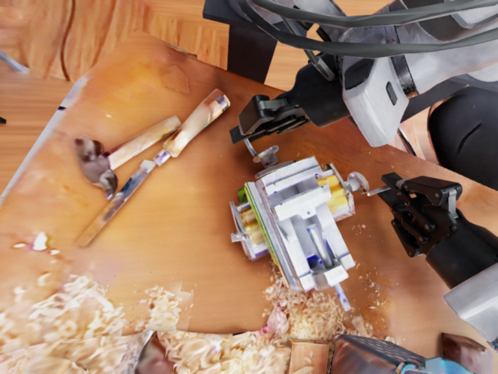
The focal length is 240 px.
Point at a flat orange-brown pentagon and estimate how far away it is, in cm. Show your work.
Position in the image: (172, 78)
Edges: (164, 83), (187, 79)
Size in pixels = √((187 − 164)² + (83 − 79)²) = 23 px
Physical size ≈ 4.1 cm
Distance from the camera = focal length × physical size / size in pixels = 240 × 4.1 / 23 = 42.8 cm
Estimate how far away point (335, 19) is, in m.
0.10
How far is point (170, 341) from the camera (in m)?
0.34
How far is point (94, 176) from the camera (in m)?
0.37
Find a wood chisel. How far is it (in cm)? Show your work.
Position in the image: (207, 110)
Edges: (74, 244), (224, 94)
Size in pixels = √((224 − 74)² + (244 − 94)²) = 212 px
Physical size ≈ 32.5 cm
Distance from the camera = focal length × physical size / size in pixels = 240 × 32.5 / 212 = 36.8 cm
